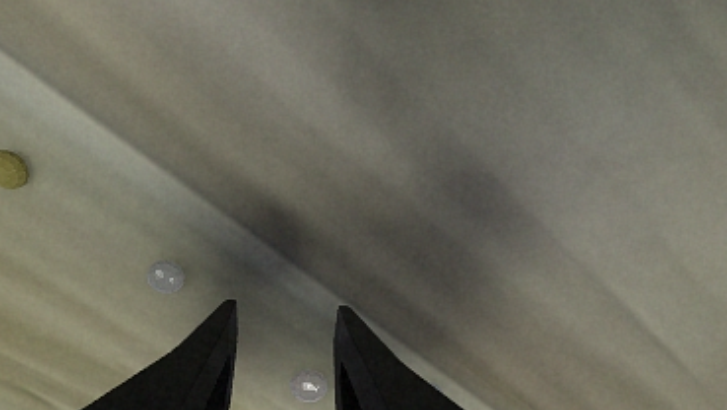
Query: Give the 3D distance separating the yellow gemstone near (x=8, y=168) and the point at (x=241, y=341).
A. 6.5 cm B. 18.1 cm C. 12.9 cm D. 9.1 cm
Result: D
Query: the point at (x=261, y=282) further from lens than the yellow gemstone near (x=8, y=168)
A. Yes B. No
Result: A
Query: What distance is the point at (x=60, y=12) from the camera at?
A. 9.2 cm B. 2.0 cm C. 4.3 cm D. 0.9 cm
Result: A
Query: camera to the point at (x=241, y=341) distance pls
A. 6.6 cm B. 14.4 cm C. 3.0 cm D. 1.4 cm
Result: B
